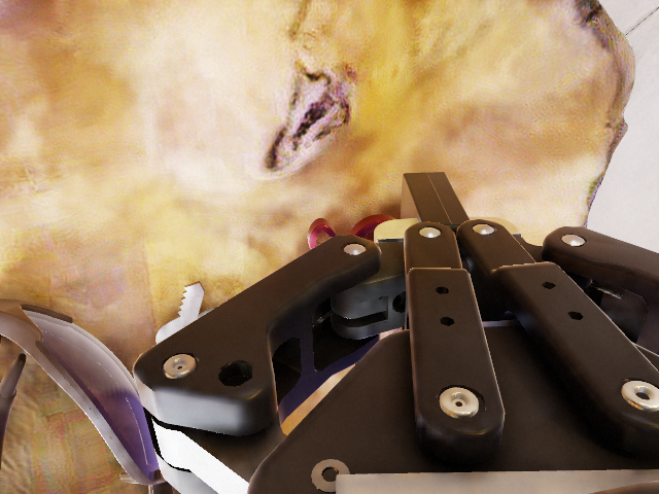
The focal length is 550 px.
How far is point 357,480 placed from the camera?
0.070m

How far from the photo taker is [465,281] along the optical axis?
10.1cm

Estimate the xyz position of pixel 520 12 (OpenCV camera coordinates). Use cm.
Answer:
(5.1, -6.3, 14.8)

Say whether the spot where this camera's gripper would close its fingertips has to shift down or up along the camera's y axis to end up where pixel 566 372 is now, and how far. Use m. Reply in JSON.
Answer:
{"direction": "down", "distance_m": 0.033}

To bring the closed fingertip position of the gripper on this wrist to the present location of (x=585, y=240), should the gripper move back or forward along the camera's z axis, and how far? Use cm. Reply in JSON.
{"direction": "back", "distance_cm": 5.1}

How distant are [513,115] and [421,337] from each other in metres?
0.105

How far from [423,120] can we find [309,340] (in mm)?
88

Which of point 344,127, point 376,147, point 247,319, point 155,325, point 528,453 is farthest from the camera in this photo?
point 155,325

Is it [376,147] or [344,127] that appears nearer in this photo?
[344,127]

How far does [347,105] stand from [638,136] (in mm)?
160

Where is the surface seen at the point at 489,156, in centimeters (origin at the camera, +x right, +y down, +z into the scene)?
(5.1, -2.9, 17.5)

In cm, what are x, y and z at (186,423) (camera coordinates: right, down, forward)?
(-2.3, 2.8, 8.8)

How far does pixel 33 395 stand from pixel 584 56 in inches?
7.77

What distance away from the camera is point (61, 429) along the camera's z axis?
0.612 feet

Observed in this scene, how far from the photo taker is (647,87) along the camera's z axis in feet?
0.738

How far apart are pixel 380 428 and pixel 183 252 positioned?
0.112 meters

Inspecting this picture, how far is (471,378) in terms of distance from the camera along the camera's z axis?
7.9 cm

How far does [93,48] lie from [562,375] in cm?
12.2

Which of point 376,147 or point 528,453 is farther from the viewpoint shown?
point 376,147

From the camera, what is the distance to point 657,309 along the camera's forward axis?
0.356 ft

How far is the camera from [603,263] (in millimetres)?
113

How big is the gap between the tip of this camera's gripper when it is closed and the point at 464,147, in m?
0.024

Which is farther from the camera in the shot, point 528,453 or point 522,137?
point 522,137

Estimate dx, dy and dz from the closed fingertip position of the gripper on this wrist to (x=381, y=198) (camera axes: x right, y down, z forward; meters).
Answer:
(-0.012, -0.002, 0.007)

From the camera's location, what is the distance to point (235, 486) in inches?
3.27

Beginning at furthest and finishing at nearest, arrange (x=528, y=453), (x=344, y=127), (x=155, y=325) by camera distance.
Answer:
1. (x=155, y=325)
2. (x=344, y=127)
3. (x=528, y=453)

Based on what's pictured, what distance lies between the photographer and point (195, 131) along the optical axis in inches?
5.50
